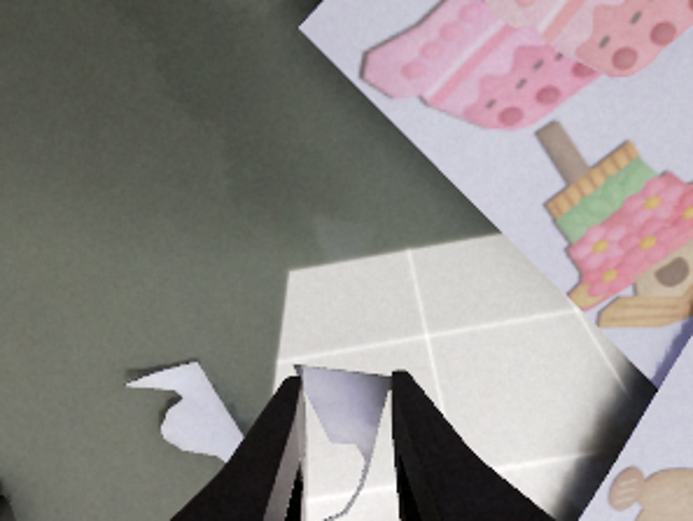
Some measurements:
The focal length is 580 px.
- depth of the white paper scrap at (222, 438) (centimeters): 16
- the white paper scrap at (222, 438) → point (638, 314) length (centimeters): 11
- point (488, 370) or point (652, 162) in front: point (652, 162)
